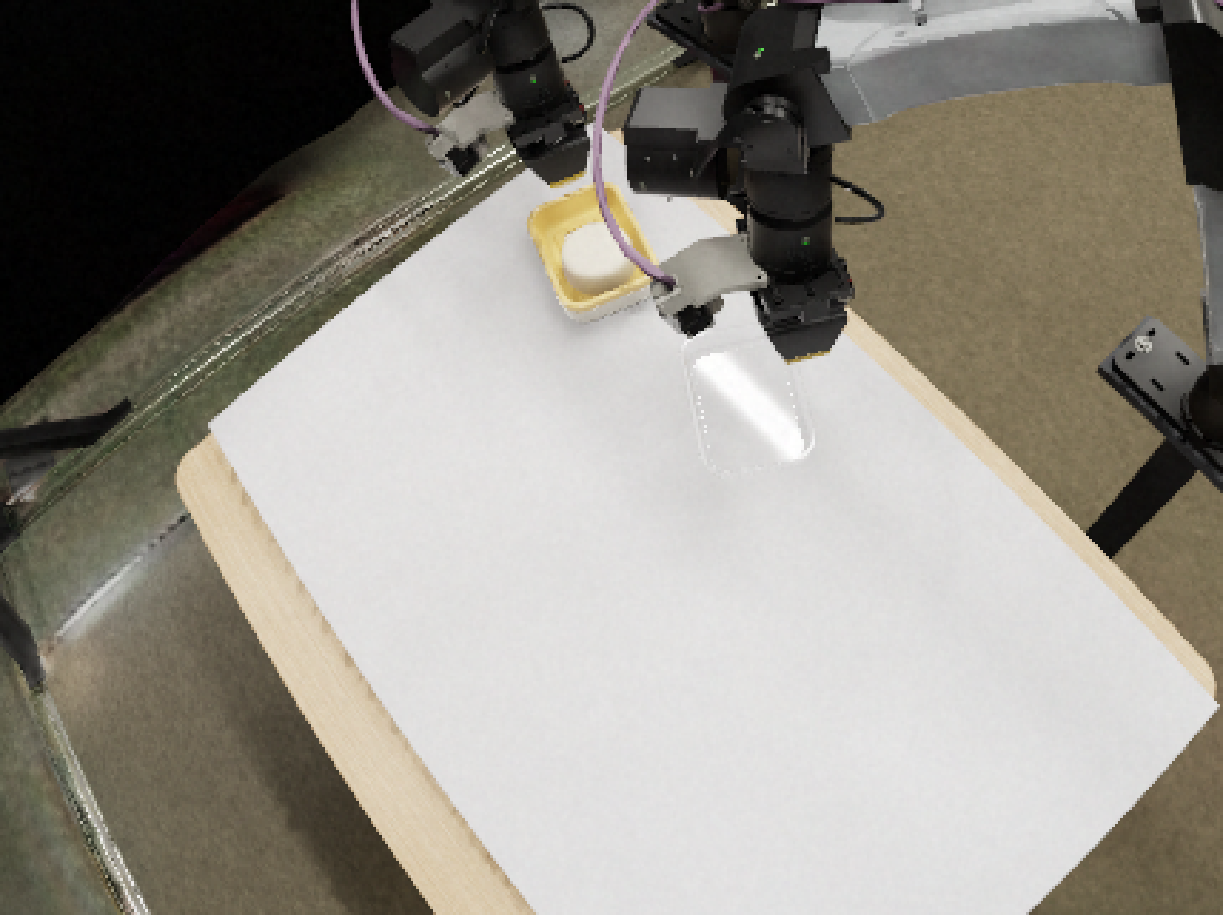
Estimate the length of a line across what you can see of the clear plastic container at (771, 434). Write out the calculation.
Real size ≈ 9.6 cm
Edge pixels: (689, 410), (803, 387)
Size in pixels = sqrt((803 - 689)^2 + (410 - 387)^2) = 116 px
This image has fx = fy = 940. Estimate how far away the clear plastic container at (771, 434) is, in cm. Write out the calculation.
Distance from the camera = focal length * real size / size in pixels = 940 * 9.6 / 116 = 77.8 cm
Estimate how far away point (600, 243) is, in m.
0.823
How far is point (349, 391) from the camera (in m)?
0.854
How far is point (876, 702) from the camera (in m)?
0.678
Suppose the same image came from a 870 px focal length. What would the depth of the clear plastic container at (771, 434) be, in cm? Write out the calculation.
Distance from the camera = focal length * real size / size in pixels = 870 * 9.6 / 116 = 72.0 cm
